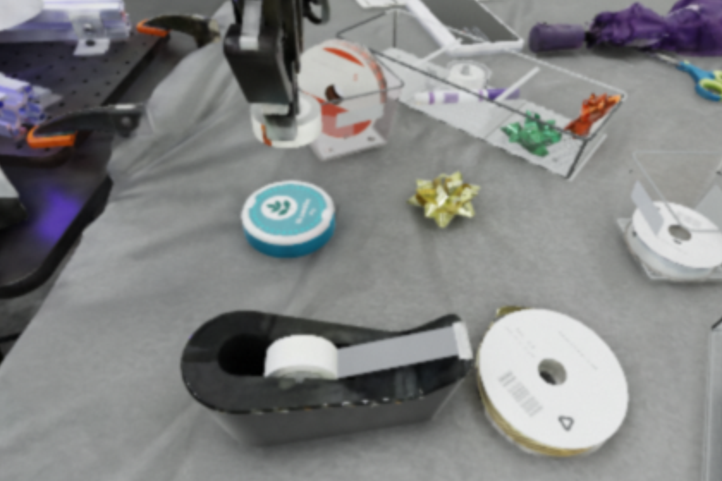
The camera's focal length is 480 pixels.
the black tape dispenser @ [253, 413] width across: 71mm
the black tape dispenser @ [253, 413] measured length: 151mm
the white tape roll @ [308, 115] or the dark purple crinkled fabric @ [693, 19] farther away: The dark purple crinkled fabric
the white tape roll @ [308, 115] / the black tape dispenser @ [253, 413] distance: 214mm
